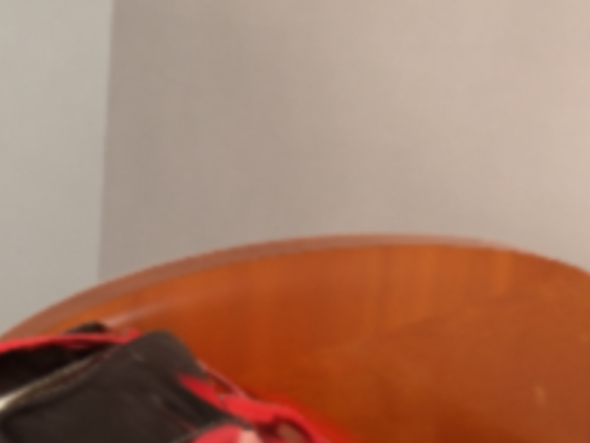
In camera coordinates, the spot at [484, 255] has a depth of 0.719 m.
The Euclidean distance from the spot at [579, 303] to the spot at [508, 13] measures 0.340 m.
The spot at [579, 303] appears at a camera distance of 0.752 m.
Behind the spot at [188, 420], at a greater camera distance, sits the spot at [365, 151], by 0.742 m.
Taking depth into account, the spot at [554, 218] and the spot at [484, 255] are 0.245 m apart.
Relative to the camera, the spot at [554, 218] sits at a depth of 0.947 m.
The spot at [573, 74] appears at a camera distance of 0.929 m.
